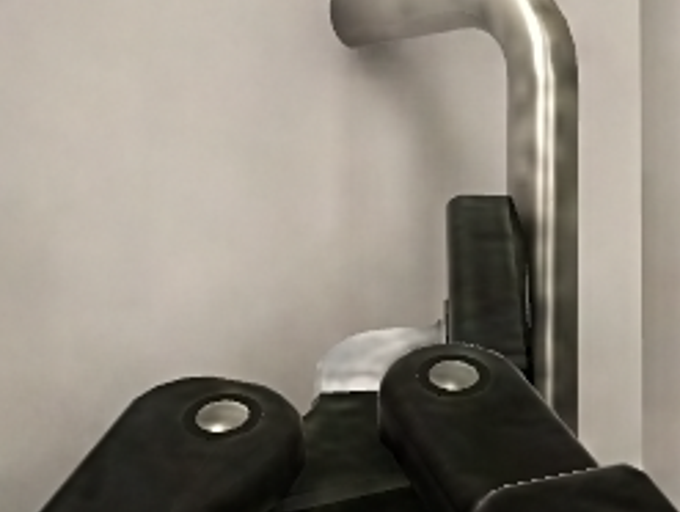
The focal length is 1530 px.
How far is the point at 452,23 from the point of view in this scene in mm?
172

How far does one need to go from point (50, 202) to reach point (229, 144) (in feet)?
0.086

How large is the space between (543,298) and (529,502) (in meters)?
0.060

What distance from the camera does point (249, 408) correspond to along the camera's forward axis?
12.0 cm

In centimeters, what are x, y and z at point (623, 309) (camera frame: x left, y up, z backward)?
(-4.4, -0.8, -23.5)

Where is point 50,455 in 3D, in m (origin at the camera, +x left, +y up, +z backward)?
(0.026, -0.018, -0.141)

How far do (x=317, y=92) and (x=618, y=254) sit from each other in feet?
0.249

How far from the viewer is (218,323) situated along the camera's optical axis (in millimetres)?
161

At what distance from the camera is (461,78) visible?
20.2cm

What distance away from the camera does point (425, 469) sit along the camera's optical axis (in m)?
0.114

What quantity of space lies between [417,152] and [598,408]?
57 millimetres

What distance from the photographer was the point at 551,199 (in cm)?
16.0

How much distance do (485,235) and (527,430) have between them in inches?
1.60

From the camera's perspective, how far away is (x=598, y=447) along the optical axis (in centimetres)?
22.6

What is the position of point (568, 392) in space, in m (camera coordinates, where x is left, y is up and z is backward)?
(-0.024, -0.014, -0.158)

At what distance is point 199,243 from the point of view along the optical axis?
15.9cm

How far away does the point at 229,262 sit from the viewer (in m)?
0.163
